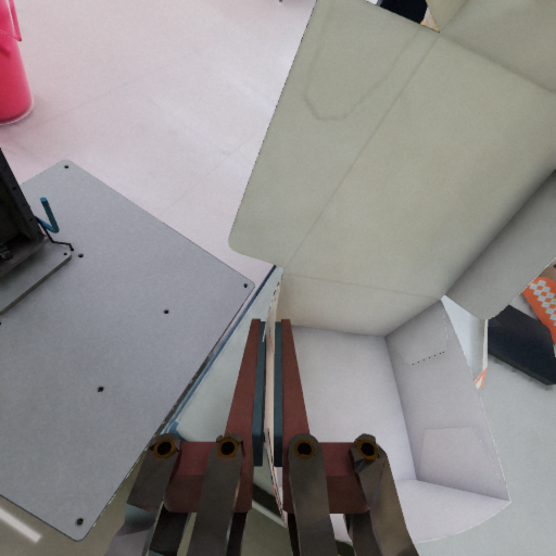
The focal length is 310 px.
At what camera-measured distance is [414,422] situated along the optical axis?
0.609ft

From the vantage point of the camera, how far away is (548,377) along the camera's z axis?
1.066ft

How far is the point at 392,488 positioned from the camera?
0.082 metres

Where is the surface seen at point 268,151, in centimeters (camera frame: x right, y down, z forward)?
(-0.3, -3.9, 9.5)

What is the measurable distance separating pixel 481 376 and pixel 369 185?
236 mm

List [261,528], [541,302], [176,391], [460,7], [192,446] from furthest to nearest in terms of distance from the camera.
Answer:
[261,528]
[176,391]
[541,302]
[192,446]
[460,7]

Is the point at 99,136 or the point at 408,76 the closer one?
the point at 408,76

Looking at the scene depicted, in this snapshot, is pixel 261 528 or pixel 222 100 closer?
pixel 261 528

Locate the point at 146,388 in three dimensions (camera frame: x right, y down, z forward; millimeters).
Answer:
(-253, 212, 596)

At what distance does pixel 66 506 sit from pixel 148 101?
5.281 ft

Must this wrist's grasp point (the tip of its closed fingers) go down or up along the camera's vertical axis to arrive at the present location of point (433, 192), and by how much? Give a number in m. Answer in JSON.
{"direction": "up", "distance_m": 0.066}

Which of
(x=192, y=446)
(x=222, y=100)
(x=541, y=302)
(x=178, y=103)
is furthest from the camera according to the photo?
(x=222, y=100)

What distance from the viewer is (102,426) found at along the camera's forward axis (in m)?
0.546

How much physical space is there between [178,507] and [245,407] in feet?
0.116

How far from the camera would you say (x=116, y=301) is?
2.134 ft

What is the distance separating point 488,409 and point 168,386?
0.529 metres

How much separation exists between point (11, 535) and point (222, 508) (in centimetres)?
102.8

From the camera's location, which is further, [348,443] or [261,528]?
[261,528]

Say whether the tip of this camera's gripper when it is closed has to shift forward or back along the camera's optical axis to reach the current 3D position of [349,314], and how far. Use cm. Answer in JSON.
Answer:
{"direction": "forward", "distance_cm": 4.1}

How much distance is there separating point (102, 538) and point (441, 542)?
0.893 meters

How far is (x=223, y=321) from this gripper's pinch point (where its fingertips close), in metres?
0.573

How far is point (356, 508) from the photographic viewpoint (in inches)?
3.83

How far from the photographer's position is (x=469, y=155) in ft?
0.385

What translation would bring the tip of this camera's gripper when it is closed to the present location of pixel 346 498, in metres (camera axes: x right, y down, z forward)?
(0.024, 0.037, -0.060)

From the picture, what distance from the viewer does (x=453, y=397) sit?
0.172 m

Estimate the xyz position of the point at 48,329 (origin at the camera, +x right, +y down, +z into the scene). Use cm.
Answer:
(-43.3, 9.7, 58.5)

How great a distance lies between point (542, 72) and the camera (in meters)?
0.096
